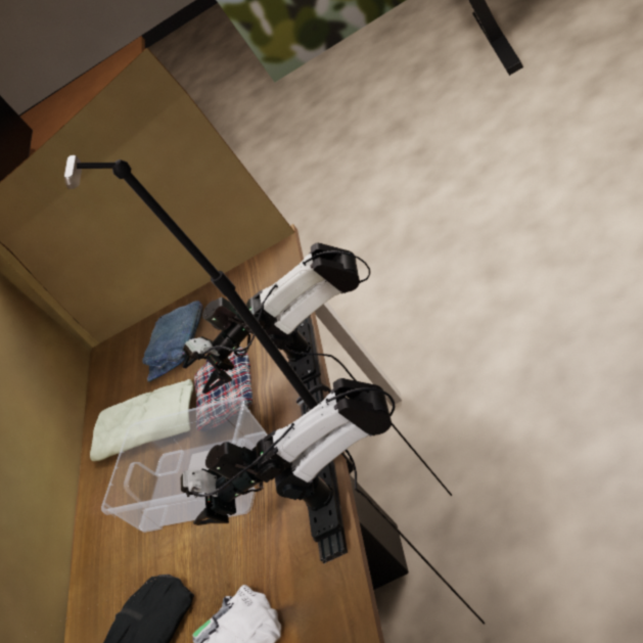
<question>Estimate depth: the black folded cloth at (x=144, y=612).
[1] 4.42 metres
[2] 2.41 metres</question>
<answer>2</answer>
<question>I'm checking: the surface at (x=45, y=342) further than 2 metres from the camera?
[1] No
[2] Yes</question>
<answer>2</answer>
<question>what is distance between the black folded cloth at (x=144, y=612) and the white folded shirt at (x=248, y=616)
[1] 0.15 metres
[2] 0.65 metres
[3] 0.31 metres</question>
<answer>3</answer>
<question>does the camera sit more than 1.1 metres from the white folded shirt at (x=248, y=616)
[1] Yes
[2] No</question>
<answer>1</answer>
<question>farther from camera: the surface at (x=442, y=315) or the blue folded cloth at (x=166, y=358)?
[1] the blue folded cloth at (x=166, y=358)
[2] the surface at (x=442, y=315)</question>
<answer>2</answer>
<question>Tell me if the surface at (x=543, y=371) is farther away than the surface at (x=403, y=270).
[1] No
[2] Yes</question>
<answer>1</answer>
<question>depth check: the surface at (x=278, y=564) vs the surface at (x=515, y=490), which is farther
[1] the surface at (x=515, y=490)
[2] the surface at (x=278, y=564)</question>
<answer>1</answer>
